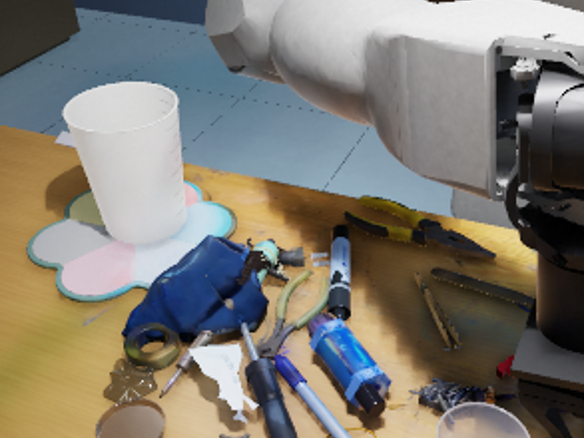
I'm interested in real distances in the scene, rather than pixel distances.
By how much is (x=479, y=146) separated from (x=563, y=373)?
0.422ft

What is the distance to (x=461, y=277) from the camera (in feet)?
2.04

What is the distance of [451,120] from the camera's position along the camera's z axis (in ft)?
1.19

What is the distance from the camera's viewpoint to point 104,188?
642mm

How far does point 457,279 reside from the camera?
2.040 ft

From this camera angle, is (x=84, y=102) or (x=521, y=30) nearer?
(x=521, y=30)

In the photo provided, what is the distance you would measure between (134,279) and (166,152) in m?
0.12

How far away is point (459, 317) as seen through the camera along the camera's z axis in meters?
0.59

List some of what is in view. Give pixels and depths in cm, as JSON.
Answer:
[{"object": "measuring cup", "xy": [126, 150], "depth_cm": 61.0}, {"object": "dark blue cloth", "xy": [186, 287], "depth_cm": 59.0}]

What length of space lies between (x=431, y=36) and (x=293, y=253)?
331mm

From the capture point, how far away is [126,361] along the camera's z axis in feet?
1.85

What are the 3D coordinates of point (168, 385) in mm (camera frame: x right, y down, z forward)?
(-99, 133, 533)

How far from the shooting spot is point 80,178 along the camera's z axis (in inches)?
31.73

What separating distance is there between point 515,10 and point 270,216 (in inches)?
16.08

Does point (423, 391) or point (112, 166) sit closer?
point (423, 391)

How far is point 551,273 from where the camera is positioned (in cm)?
34.7

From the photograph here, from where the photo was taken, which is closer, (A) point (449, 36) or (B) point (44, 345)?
(A) point (449, 36)

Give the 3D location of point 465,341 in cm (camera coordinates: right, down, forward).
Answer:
(15.0, 10.6, 56.9)
